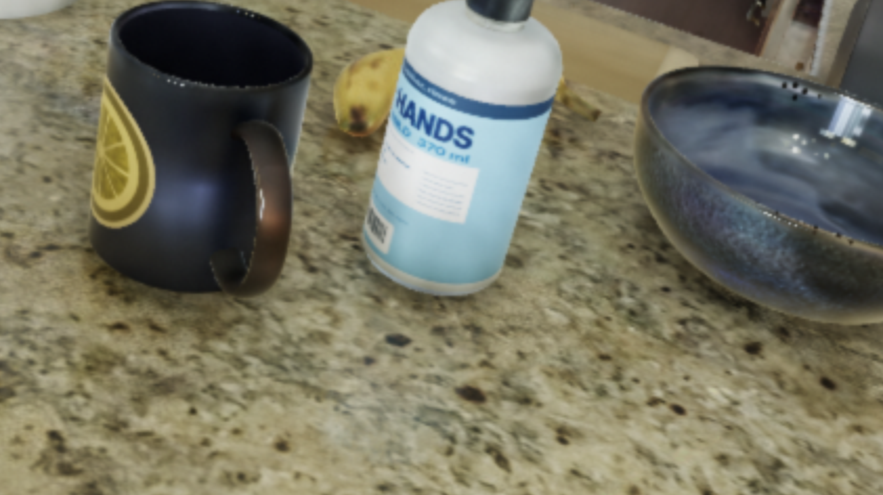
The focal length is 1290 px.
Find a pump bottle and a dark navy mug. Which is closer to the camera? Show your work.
Pump bottle: at (428, 208), depth ≈ 55.4 cm
Dark navy mug: at (231, 124), depth ≈ 50.3 cm
Compare the depths: 50.3 < 55.4
Closer to the camera: dark navy mug
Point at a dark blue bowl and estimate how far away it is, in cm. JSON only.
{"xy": [707, 162], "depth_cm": 72.3}
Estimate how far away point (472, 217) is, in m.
0.555
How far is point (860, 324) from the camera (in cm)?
62.6
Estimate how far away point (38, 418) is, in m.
0.462
